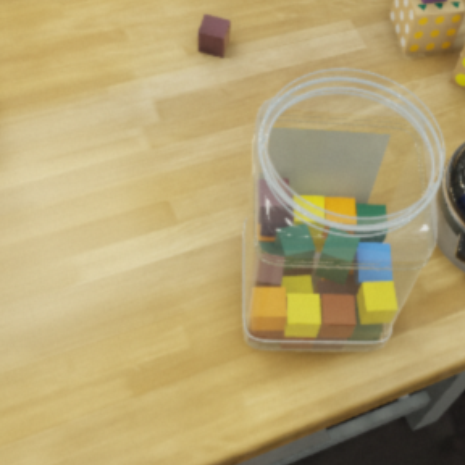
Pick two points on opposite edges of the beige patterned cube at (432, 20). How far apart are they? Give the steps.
Physical size ≈ 7.5 cm
Endpoints: (391, 9), (459, 27)
Size in pixels = √((459 − 391)² + (27 − 9)²) = 70 px
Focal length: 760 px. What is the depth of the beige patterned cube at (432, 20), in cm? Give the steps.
Distance from the camera = focal length × physical size / size in pixels = 760 × 7.5 / 70 = 81.4 cm
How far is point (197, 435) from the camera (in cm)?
57.3
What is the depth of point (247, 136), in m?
0.702
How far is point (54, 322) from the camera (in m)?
0.594
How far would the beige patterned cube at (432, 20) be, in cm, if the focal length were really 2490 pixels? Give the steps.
Distance from the camera = focal length × physical size / size in pixels = 2490 × 7.5 / 70 = 266.8 cm
